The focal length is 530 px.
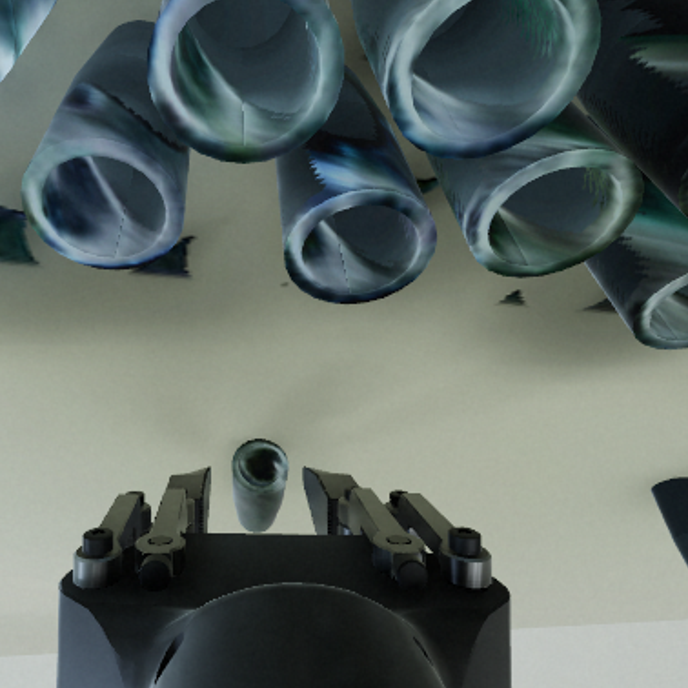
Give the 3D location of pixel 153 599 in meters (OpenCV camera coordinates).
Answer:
(-0.039, 0.049, 0.102)

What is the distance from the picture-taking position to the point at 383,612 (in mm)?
92

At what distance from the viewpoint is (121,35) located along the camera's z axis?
87mm

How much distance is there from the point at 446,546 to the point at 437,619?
17 mm

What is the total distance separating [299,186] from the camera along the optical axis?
8.2 cm

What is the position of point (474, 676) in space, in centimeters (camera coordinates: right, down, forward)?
(1.9, 5.8, 10.9)

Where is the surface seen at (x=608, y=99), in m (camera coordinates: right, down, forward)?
(0.041, -0.042, 0.097)

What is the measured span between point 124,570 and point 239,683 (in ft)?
0.19

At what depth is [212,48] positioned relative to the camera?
0.08 metres

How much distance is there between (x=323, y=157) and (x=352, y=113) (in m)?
0.01

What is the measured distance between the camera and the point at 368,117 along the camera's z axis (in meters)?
0.09

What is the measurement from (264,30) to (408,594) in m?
0.11

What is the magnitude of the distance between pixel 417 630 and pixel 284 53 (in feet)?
0.33

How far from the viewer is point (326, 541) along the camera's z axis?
0.452 feet

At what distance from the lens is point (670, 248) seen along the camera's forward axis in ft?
0.34

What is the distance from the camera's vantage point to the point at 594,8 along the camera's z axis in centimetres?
6.3

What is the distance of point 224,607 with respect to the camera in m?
0.09

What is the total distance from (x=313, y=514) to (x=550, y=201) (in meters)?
0.14
